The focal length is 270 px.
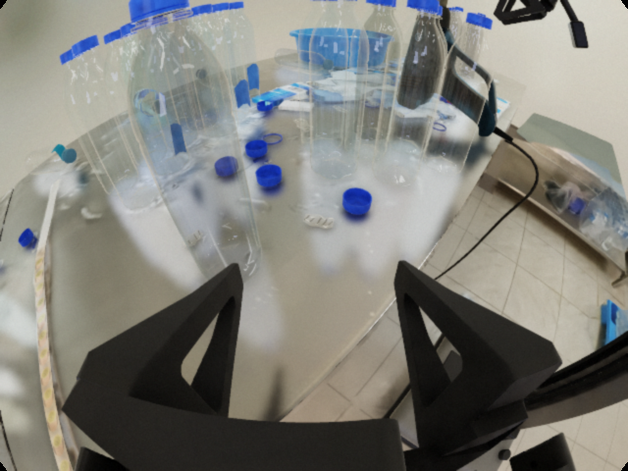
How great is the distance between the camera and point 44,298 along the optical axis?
178 mm

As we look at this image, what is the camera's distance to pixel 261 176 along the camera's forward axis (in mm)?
300

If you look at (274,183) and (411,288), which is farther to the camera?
(274,183)

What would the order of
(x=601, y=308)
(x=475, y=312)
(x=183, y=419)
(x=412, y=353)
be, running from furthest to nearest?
1. (x=601, y=308)
2. (x=412, y=353)
3. (x=475, y=312)
4. (x=183, y=419)

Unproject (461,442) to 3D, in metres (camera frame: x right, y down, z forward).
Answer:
(0.041, 0.058, 0.051)

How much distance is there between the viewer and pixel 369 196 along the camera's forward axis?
264 millimetres

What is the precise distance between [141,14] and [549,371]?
0.592 ft

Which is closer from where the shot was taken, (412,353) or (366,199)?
(412,353)

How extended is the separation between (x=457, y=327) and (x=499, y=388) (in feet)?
0.074

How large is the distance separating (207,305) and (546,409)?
79.7 cm

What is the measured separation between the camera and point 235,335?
4.06 inches

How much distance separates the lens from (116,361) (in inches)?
1.69

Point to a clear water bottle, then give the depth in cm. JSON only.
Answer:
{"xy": [213, 227], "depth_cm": 15.0}

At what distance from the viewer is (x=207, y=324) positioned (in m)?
0.078

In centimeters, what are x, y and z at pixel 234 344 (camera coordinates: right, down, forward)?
(-3.3, 4.5, 10.1)

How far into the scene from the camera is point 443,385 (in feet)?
0.275

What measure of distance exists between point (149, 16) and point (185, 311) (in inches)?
4.61

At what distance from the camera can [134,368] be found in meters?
0.042
